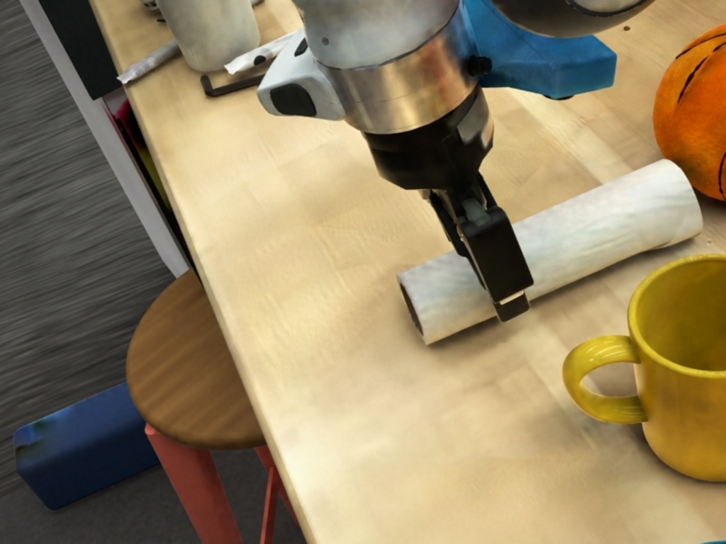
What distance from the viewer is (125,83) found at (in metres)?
1.04

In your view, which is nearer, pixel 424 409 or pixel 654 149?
pixel 424 409

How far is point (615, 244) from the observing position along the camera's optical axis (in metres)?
0.67

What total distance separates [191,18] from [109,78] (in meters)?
0.71

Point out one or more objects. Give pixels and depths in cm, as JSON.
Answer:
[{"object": "allen key", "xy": [246, 85], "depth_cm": 98.5}, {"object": "white stick", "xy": [233, 66], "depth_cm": 99.1}, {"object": "white paper roll", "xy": [597, 243], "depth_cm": 66.4}, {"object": "short wrapped straw", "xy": [174, 47], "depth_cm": 106.5}]

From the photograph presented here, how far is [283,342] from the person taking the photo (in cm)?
72.6

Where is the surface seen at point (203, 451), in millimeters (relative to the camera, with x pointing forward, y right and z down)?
(1208, -193, 218)

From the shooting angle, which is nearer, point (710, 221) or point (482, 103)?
point (482, 103)

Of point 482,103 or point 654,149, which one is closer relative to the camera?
point 482,103

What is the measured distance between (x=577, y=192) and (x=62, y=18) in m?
1.06

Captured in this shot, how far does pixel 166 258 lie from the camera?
2305 millimetres

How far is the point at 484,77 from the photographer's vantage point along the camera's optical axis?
0.56 m

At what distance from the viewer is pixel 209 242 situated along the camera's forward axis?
2.724 feet

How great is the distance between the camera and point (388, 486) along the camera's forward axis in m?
0.61

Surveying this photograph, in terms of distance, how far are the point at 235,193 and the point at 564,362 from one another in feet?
1.36

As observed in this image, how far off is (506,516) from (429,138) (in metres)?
0.22

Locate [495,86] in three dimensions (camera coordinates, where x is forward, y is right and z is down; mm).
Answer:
(563, 75, -105)

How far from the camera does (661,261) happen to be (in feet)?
2.27
